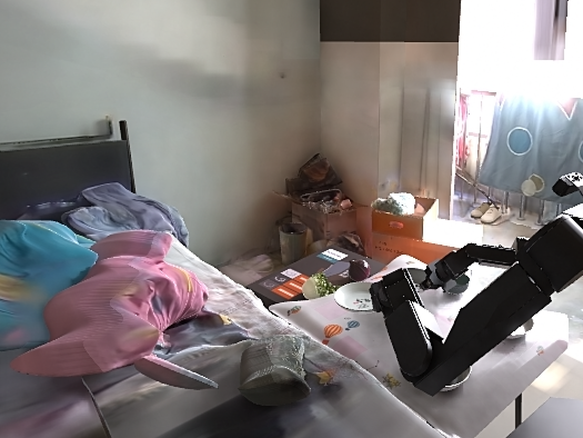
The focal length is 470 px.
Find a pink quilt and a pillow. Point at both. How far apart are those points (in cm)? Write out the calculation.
Pink quilt: at (108, 279), depth: about 127.2 cm
Pillow: at (279, 354), depth: about 122.1 cm
Offset in the image plane: about 50.2 cm
Depth offset = 127.2 - 122.1 = 5.1 cm
Distance = sqrt(offset in the image plane^2 + depth offset^2) = sqrt(50.2^2 + 5.1^2) = 50.5 cm
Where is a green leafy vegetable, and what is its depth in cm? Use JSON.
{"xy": [317, 286], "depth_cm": 176.0}
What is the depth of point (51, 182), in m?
2.151
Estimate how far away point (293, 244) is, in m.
2.894
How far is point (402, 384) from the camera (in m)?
1.273
